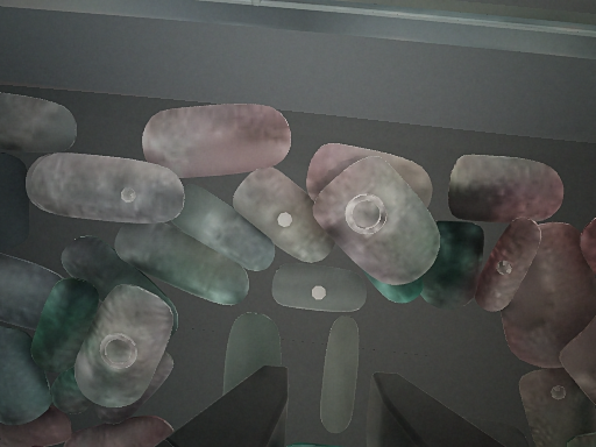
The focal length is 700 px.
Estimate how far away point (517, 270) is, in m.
0.111
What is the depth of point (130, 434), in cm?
12.6
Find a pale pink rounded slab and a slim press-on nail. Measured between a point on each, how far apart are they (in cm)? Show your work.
Pale pink rounded slab: pixel (245, 147), depth ≈ 11.2 cm
Slim press-on nail: pixel (341, 396), depth ≈ 12.1 cm
Gap in the image plane ≈ 4.5 cm
Depth gap = 12.1 − 11.2 = 0.9 cm
Total distance = √(gap in the image plane² + depth gap²) = √(4.5² + 0.9²) = 4.6 cm
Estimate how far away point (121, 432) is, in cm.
12.6
